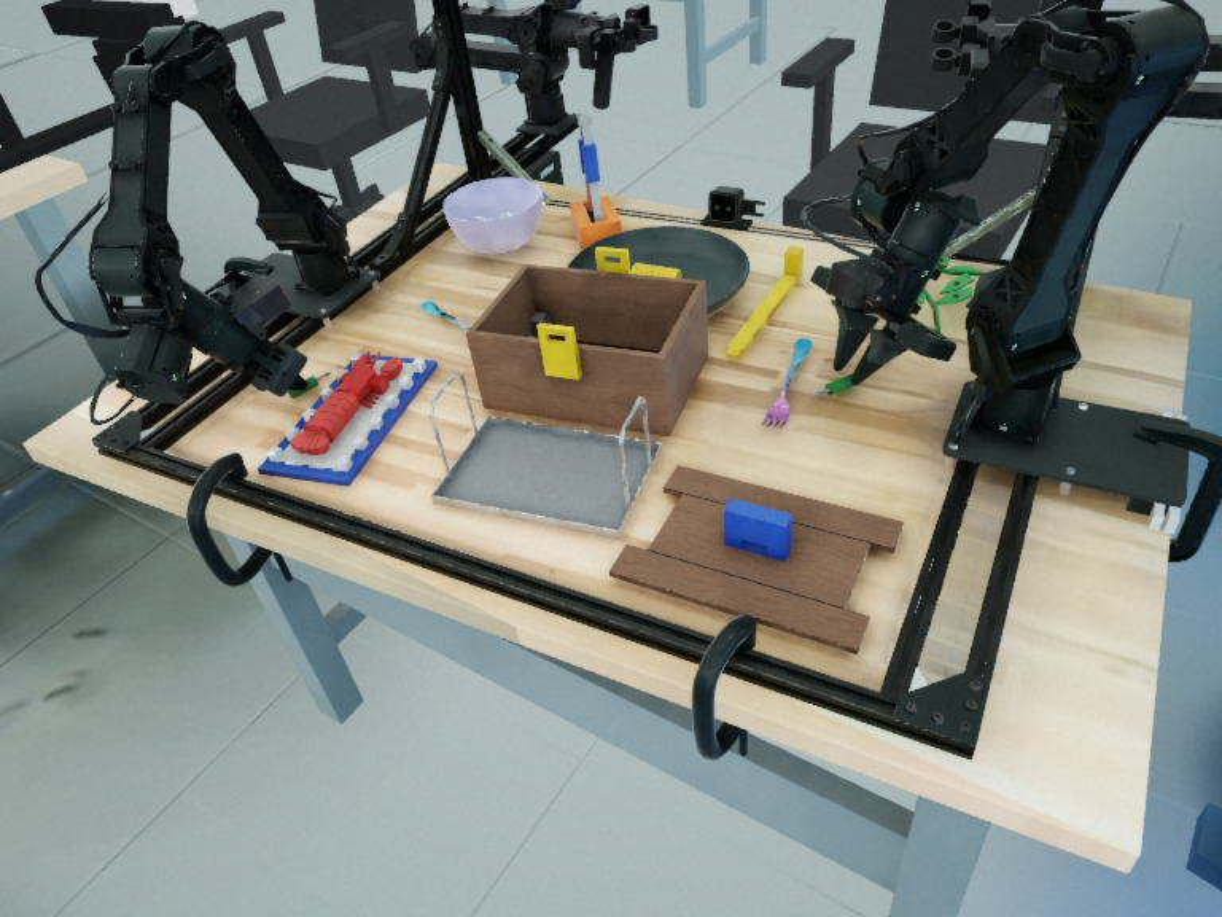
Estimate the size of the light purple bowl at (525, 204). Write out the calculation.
Real span ≈ 13.8 cm
Edge pixels: (445, 215), (540, 215)
Span in the image = 540 - 445 = 95 px
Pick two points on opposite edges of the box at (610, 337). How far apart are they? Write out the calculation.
Real span ≈ 27.0 cm
Edge pixels: (479, 317), (707, 352)
Span in the image = √((707 - 479)² + (352 - 317)²) = 231 px
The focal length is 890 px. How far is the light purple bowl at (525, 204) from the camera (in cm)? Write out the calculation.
Depth = focal length · real span / span in the image = 890 · 13.8 / 95 = 129.3 cm
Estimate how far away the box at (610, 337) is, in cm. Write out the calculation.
Depth = focal length · real span / span in the image = 890 · 27.0 / 231 = 104.0 cm
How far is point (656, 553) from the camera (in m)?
0.838
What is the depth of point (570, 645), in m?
0.783
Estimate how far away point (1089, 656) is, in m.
0.723
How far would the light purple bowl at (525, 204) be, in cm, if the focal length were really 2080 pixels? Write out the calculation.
Depth = focal length · real span / span in the image = 2080 · 13.8 / 95 = 302.1 cm
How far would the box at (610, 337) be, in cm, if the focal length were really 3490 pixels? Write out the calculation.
Depth = focal length · real span / span in the image = 3490 · 27.0 / 231 = 407.9 cm
